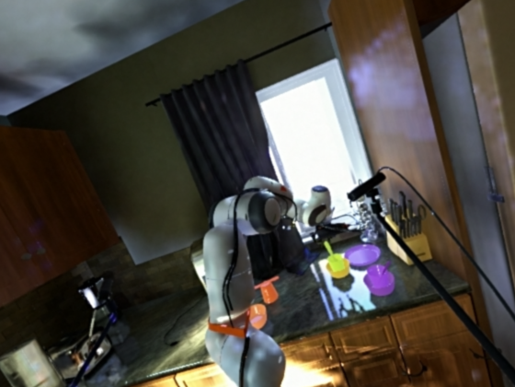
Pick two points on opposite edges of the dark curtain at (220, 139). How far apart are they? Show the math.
Actual size ≈ 53.5 cm
Opposite edges: (183, 155), (264, 122)
Apparent size = √((264 − 183)² + (155 − 122)²) = 87 px
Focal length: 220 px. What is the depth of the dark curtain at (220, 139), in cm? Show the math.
Depth = focal length × actual size / apparent size = 220 × 53.5 / 87 = 135.3 cm
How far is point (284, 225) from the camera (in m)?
1.298
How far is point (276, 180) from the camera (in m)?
1.297
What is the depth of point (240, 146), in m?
1.268
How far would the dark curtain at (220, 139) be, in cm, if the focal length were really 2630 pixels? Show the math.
Depth = focal length × actual size / apparent size = 2630 × 53.5 / 87 = 1617.3 cm
